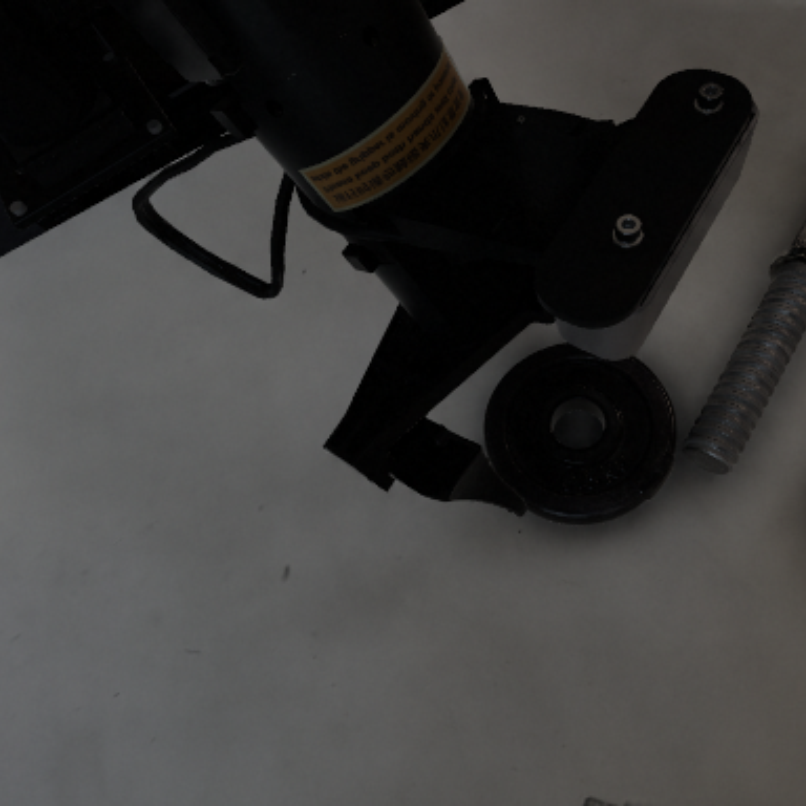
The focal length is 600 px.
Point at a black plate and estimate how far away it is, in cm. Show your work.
Position in the image: (645, 469)
Endpoints: (521, 361), (644, 503)
Apparent size = √((644 - 521)² + (503 - 361)²) = 188 px
Actual size ≈ 9.2 cm
Distance = focal length · actual size / apparent size = 600 · 9.2 / 188 = 29.4 cm
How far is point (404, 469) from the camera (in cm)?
21.0
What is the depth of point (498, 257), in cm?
15.3
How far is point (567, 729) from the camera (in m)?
0.255
